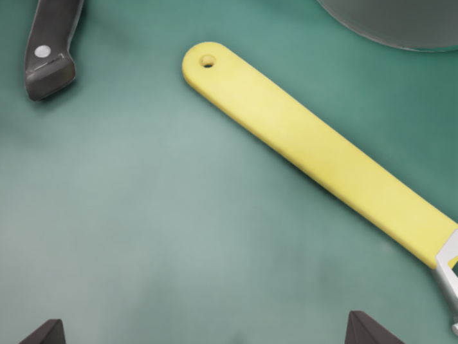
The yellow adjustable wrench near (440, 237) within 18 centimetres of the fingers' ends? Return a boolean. True
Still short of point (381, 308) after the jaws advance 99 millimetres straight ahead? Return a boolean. False
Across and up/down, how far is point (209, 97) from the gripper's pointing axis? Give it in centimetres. In gripper coordinates, pointing the fingers straight at point (209, 97) calls for a shift of 0.2 centimetres to the right and 1.7 centimetres up.
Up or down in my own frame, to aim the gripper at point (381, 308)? To aim directly at point (381, 308), the end effector must shift, in its own frame, down.
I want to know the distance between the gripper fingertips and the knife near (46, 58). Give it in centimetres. Roughly 15.4 centimetres.
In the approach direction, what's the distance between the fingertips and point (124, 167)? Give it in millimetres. 107 millimetres ahead.
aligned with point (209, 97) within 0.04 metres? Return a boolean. True
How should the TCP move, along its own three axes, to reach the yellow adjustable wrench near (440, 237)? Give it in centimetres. The gripper should go 9.2 centimetres to the right, 2.3 centimetres down and 7.3 centimetres forward.
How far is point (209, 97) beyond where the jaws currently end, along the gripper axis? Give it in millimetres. Estimated 128 millimetres.
